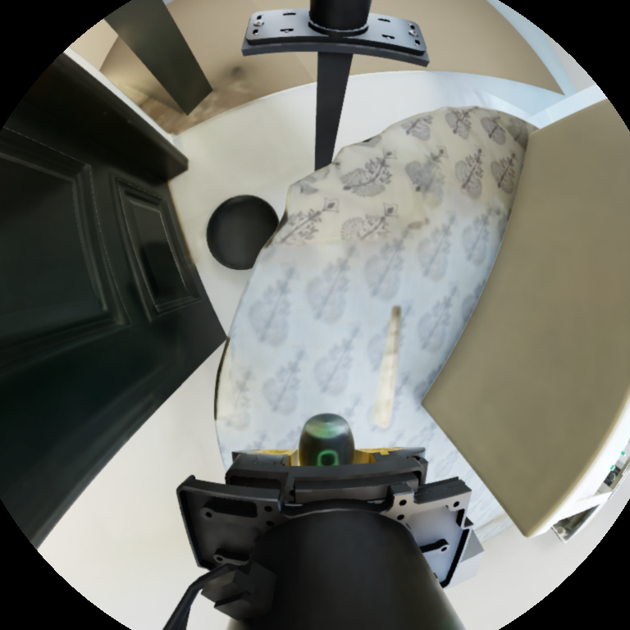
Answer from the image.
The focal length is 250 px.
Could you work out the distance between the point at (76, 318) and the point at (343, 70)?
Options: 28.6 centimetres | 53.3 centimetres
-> 53.3 centimetres
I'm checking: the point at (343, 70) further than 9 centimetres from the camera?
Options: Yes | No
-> Yes
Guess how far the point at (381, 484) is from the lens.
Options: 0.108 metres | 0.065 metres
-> 0.065 metres
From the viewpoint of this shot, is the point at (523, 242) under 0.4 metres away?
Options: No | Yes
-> Yes
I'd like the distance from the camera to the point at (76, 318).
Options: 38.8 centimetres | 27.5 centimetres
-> 27.5 centimetres
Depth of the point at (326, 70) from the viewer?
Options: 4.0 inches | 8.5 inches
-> 8.5 inches
